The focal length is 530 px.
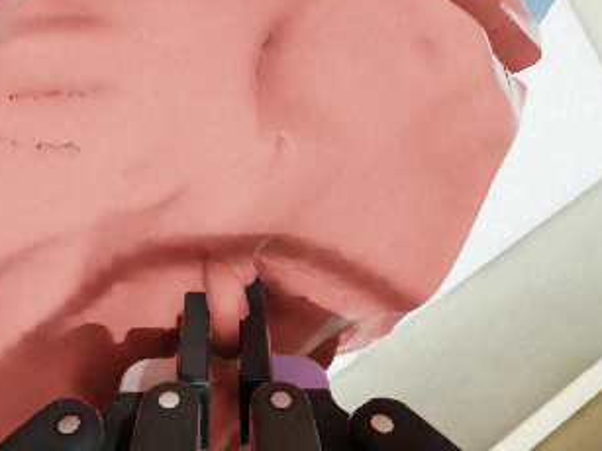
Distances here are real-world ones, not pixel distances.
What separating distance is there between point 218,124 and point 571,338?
255 millimetres

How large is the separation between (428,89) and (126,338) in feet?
0.352

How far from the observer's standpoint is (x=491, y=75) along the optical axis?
14.9 cm

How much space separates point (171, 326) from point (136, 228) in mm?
28

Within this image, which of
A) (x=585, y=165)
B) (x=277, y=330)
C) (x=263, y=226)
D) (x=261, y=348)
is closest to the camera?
(x=261, y=348)

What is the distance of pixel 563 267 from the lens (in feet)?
1.214

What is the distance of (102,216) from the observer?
0.119 meters

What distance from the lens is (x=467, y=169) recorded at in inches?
6.67

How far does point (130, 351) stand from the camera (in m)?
0.141

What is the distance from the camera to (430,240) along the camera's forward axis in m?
0.180

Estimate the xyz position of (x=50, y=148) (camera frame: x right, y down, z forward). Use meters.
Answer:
(-0.057, -0.017, 0.111)

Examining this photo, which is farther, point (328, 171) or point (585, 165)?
point (585, 165)

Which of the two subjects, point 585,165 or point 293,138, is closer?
point 293,138

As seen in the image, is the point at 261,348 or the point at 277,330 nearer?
the point at 261,348

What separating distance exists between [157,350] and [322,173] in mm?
69

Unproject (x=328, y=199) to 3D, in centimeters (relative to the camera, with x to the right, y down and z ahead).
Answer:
(0.7, -0.8, 15.5)

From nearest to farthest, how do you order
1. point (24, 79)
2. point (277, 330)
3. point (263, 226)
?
point (24, 79)
point (263, 226)
point (277, 330)

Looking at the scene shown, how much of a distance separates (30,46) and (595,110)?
461mm

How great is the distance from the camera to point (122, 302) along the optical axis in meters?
0.145

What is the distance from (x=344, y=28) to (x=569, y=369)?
22.5 centimetres

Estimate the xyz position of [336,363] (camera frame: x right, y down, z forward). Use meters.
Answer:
(0.022, 0.095, 0.388)

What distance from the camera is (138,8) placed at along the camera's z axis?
108 millimetres

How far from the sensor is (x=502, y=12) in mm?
159
